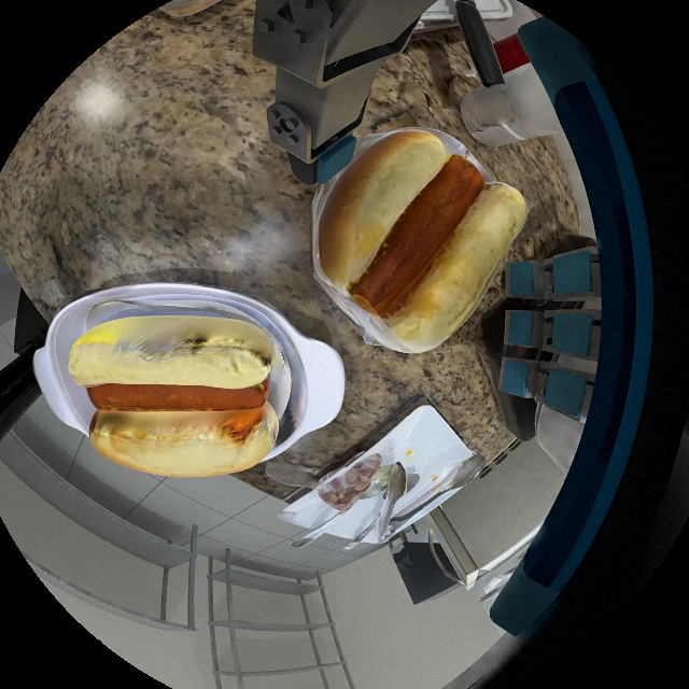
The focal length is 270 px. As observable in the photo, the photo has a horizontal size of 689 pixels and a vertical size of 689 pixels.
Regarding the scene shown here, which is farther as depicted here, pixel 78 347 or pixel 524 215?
pixel 524 215

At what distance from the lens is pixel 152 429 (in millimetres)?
129

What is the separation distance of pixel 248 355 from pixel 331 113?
4.36 inches

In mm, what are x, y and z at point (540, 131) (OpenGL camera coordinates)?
(144, 156, -110)

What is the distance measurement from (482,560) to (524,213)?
521 millimetres

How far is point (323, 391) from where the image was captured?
0.167 m

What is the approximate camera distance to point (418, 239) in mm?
141

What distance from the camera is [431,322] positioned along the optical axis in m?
0.138

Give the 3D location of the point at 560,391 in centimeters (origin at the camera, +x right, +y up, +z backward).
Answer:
(12.2, -2.6, -11.4)

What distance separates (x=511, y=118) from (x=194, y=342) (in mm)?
259

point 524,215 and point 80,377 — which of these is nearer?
point 80,377

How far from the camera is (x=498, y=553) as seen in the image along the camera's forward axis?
12.10 inches

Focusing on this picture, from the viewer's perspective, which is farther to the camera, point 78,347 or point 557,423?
point 557,423

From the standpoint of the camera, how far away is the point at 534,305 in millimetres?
200

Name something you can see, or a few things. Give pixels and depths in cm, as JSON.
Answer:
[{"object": "chopped meat", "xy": [338, 494], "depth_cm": 24.8}, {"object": "hot dog", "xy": [439, 296], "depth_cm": 13.8}]

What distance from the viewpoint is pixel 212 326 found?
13.3 centimetres

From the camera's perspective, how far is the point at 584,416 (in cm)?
9.5

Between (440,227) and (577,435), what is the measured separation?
198 mm
